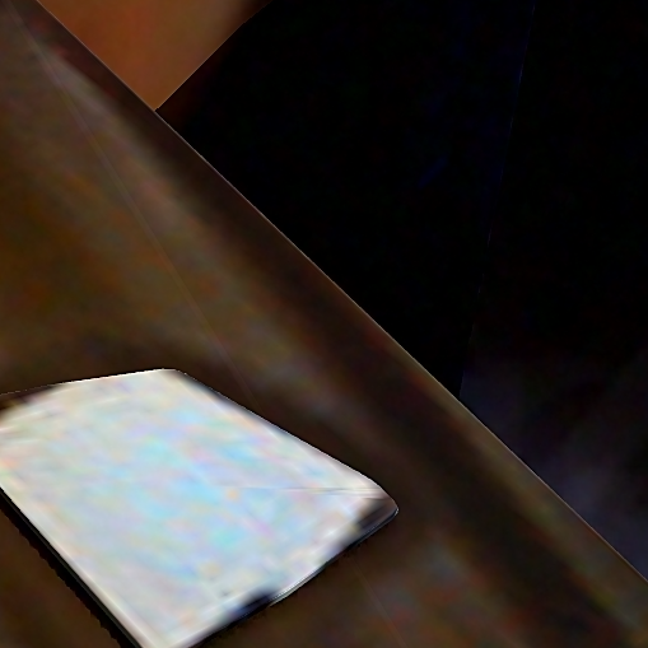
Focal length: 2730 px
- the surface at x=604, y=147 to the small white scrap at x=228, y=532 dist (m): 0.75
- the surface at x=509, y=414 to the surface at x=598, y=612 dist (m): 0.63
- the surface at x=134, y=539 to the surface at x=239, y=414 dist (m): 0.03
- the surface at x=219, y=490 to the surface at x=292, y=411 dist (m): 0.02
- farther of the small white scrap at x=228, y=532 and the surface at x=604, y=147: surface at x=604, y=147
